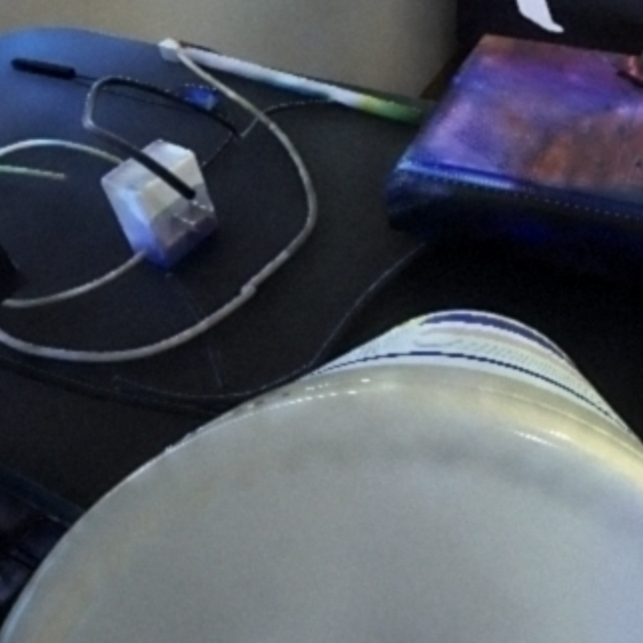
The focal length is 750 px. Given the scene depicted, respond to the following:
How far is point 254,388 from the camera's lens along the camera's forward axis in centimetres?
37.7

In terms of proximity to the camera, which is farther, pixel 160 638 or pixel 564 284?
pixel 564 284

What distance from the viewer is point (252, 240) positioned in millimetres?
449

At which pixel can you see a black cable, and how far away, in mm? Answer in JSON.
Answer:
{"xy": [152, 406], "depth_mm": 316}

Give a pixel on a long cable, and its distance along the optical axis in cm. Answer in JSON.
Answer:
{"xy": [262, 276], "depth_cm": 42.0}

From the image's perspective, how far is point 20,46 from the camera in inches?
25.30

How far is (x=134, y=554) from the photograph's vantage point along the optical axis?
9.7 cm

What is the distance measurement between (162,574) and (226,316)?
318mm

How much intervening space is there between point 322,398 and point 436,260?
33.2 centimetres

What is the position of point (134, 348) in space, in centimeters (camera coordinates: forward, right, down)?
(40.7, -8.9, 1.3)

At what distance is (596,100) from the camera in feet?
1.339

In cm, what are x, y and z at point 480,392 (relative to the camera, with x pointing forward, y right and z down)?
(9.2, 2.0, 0.9)

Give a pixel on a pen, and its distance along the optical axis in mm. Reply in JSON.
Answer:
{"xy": [292, 84], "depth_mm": 543}

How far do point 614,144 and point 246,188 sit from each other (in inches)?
8.84

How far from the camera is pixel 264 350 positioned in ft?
1.286

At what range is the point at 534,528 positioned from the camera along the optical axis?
0.283ft

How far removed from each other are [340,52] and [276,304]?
1.020 metres

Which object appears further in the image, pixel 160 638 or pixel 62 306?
pixel 62 306

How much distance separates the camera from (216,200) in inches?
18.85
